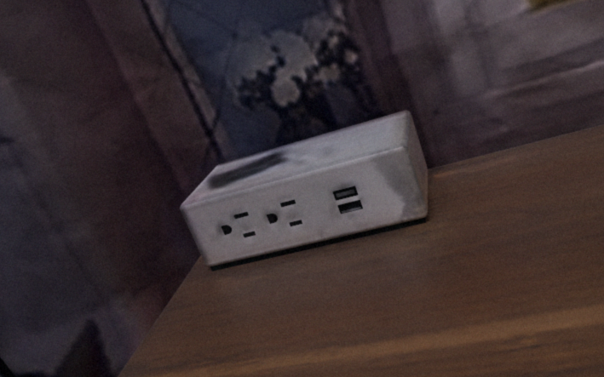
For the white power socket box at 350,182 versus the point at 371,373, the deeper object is the white power socket box at 350,182.
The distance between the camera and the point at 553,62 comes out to 340 mm.
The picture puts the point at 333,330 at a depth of 254 mm.
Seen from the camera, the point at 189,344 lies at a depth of 286 mm.
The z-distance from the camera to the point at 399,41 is 356 mm.
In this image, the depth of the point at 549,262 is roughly 243 mm.
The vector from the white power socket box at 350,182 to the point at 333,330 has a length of 88 mm.
